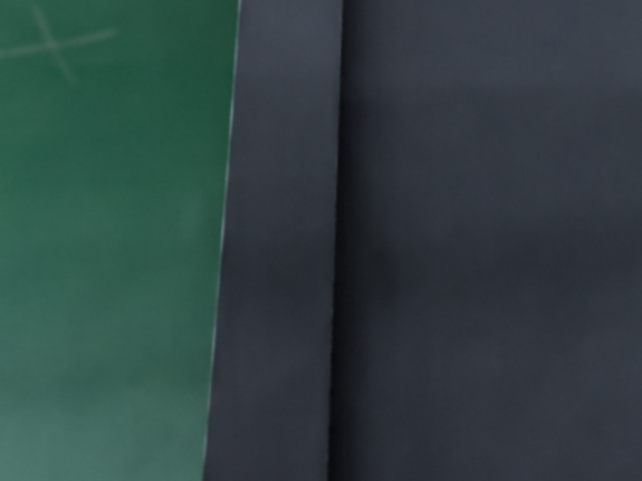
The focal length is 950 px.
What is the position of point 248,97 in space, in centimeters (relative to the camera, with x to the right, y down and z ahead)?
(-0.8, -1.5, 10.2)

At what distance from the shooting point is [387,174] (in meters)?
0.108

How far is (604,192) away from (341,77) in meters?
0.034

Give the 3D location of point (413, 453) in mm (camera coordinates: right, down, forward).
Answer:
(10, 22, 101)

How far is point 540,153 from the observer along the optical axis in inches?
4.24

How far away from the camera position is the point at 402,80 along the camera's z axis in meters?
0.111

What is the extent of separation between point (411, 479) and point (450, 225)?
2.8 cm

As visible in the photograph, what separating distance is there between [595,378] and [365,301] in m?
0.026

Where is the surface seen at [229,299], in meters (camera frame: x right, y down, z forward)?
(-0.009, 0.006, 0.097)

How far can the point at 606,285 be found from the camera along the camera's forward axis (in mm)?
103

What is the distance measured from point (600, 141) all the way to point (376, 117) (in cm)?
2.6

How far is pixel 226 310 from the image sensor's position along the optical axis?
97 mm

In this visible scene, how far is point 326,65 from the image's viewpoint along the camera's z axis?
10.2cm

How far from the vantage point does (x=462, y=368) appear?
103 millimetres

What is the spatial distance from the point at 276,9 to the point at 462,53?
0.023 m

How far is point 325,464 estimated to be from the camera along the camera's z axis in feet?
0.305

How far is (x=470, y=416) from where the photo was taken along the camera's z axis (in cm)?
10.1
